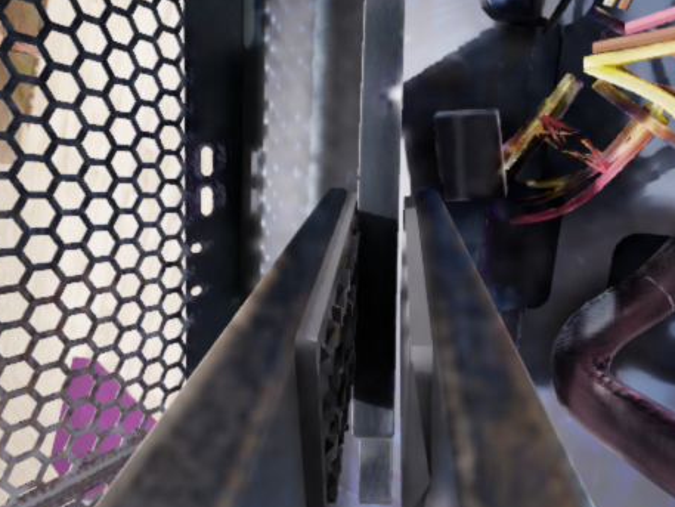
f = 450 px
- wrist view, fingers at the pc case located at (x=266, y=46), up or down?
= up
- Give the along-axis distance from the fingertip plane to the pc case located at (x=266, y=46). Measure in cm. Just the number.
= 11.0
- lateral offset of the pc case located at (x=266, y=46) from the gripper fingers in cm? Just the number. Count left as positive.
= 4.8
